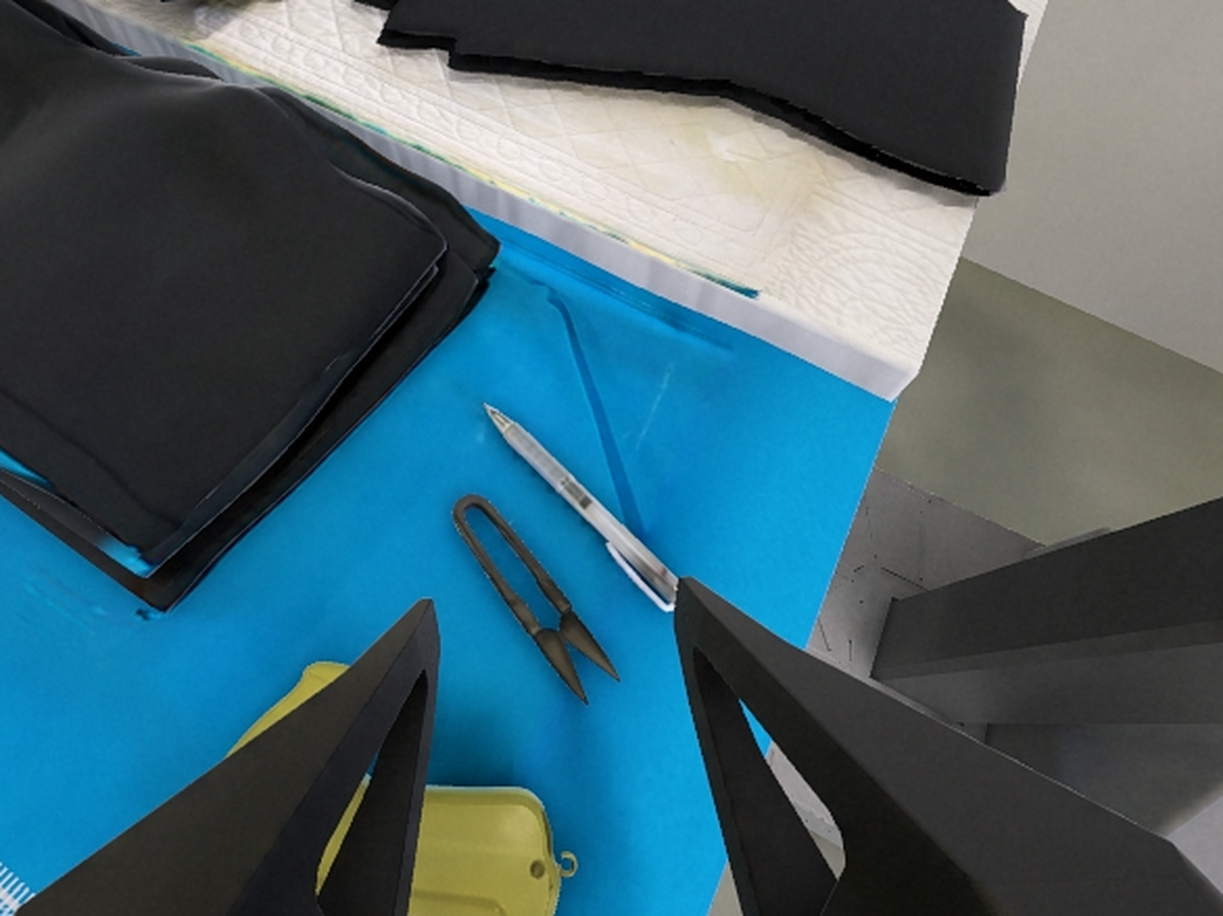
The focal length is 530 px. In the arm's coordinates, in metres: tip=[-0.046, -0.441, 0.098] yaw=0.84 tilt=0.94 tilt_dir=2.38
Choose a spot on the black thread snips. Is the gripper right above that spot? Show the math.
Black thread snips: pixel (549, 647)
Spot straight below the gripper: (539, 661)
Error right in the image ≈ 0.005 m
Error up in the image ≈ 0.005 m
Image right, in the arm's axes = (cos(yaw), sin(yaw)) = (cos(0.84), sin(0.84)) = (0.667, 0.745)
Image up, in the arm's axes = (-sin(yaw), cos(yaw)) = (-0.745, 0.667)
Move = error right * image right + error up * image up = 0.005 * (0.667, 0.745) + 0.005 * (-0.745, 0.667) = (0.000, 0.007) m
Target = tip + move = (-0.046, -0.441) + (0.000, 0.007) = (-0.046, -0.434) m
Distance to move = sqrt(0.000^2 + 0.007^2) = 0.007 m
Lined up (within 0.02 m)? 0.007 < 0.02, so yes
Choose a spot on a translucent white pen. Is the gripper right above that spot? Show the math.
Translucent white pen: pixel (595, 516)
Spot straight below the gripper: (539, 661)
Error right in the image ≈ 0.027 m
Error up in the image ≈ 0.062 m
Image right, in the arm's axes = (cos(yaw), sin(yaw)) = (cos(0.84), sin(0.84)) = (0.667, 0.745)
Image up, in the arm's axes = (-sin(yaw), cos(yaw)) = (-0.745, 0.667)
Move = error right * image right + error up * image up = 0.027 * (0.667, 0.745) + 0.062 * (-0.745, 0.667) = (-0.028, 0.061) m
Target = tip + move = (-0.046, -0.441) + (-0.028, 0.061) = (-0.074, -0.380) m
Distance to move = sqrt((-0.028)^2 + 0.061^2) = 0.067 m
Lined up (within 0.02 m)? 0.067 >= 0.02, so no
